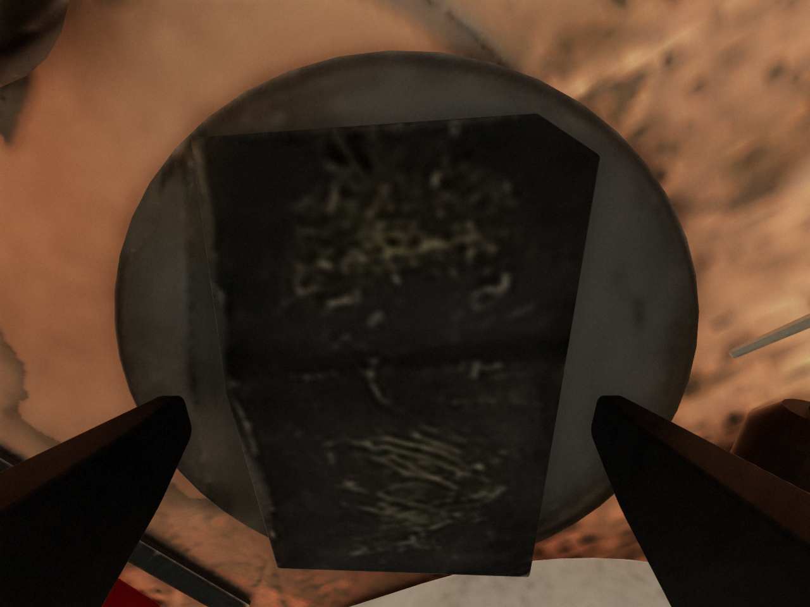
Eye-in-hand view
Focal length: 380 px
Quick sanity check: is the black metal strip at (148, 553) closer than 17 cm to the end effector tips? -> Yep.
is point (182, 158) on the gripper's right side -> Nope.
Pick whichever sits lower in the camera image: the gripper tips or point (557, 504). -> Point (557, 504).
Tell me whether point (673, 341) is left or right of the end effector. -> Right.
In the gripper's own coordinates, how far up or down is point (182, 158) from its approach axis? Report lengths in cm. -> 5.2 cm up.
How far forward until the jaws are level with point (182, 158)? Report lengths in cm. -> Around 1.0 cm.
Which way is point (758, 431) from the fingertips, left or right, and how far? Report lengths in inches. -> 3.5 in to the right.
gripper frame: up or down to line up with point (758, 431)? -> Down.
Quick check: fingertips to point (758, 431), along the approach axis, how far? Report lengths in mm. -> Around 7 mm.
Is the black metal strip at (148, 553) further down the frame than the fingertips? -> Yep.
